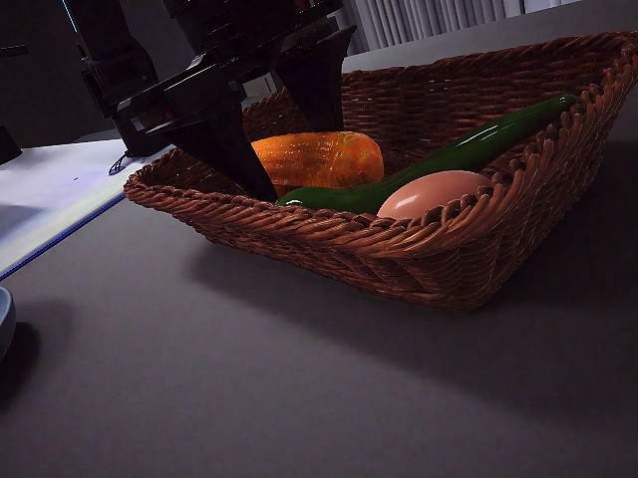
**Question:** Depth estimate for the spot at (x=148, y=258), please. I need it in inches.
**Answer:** 15.7

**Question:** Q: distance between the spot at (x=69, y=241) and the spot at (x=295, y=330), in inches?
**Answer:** 13.7

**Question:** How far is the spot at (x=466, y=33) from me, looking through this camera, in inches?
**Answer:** 26.8

